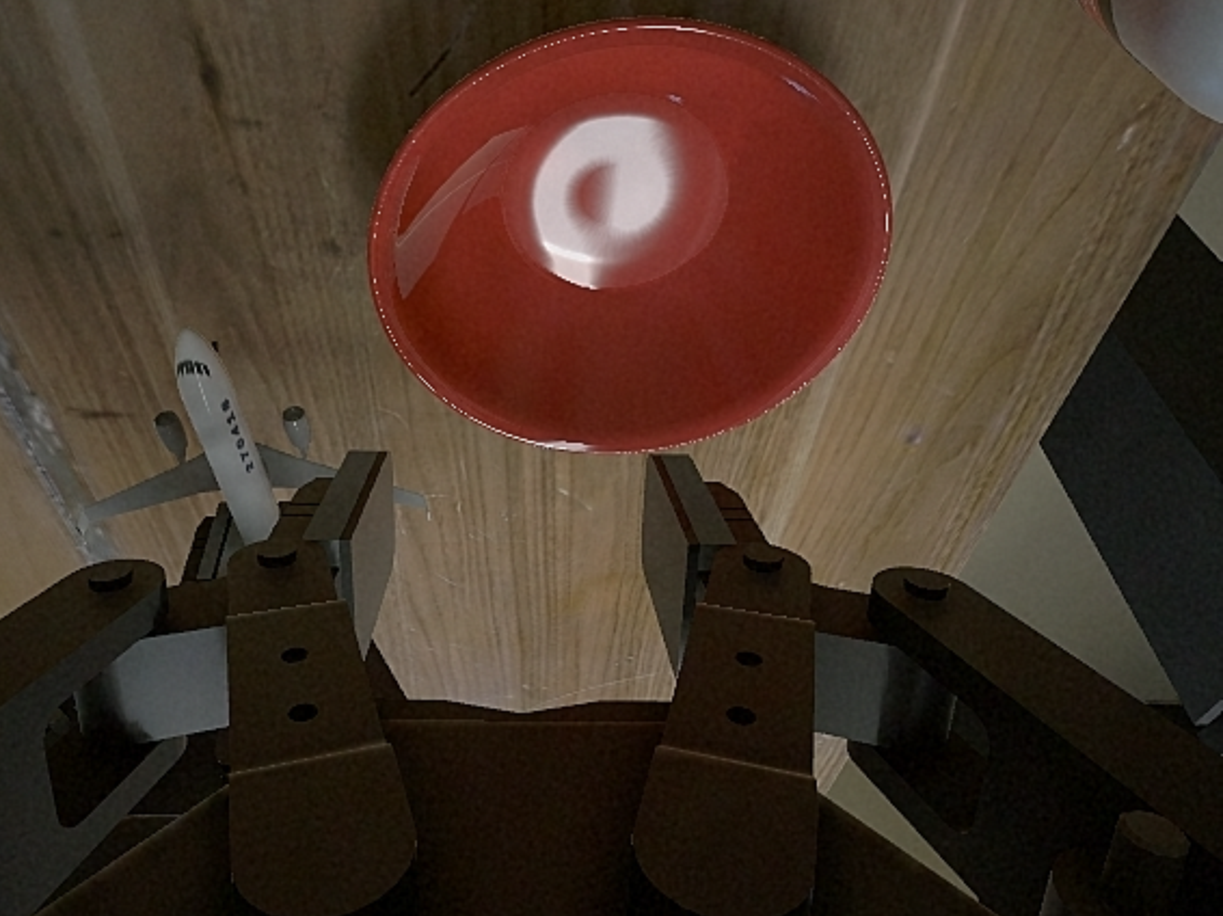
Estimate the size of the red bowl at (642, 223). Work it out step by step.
Actual span ≈ 16.2 cm
Edges: (367, 235), (892, 235)
Apparent span = 892 − 367 = 525 px
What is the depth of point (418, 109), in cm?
31.3
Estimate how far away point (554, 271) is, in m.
0.352
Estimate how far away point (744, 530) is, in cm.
13.6
